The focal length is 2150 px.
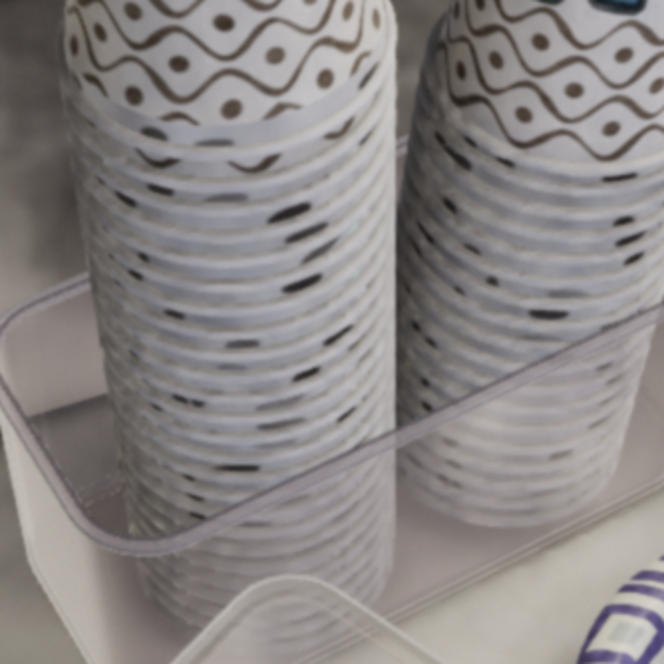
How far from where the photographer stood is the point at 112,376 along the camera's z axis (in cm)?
63.2

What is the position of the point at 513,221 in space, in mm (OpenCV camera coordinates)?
(53, -32, 634)

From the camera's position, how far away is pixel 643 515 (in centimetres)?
74.7

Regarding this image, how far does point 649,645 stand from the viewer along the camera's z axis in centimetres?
67.5

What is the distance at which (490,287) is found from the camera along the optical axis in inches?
25.80

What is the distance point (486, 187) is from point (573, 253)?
34mm

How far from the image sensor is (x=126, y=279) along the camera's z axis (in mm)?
580

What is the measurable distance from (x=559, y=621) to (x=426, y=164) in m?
0.169

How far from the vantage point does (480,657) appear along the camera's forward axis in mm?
710

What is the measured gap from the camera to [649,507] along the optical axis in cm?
74.9

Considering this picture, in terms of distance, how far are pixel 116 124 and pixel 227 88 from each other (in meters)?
0.034

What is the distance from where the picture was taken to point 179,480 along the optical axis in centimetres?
64.2

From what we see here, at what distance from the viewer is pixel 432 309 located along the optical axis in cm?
67.6

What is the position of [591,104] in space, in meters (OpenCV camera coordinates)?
(0.072, -0.063, 0.601)

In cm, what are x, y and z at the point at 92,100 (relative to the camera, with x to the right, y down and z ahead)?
(-6.0, -5.8, 53.9)
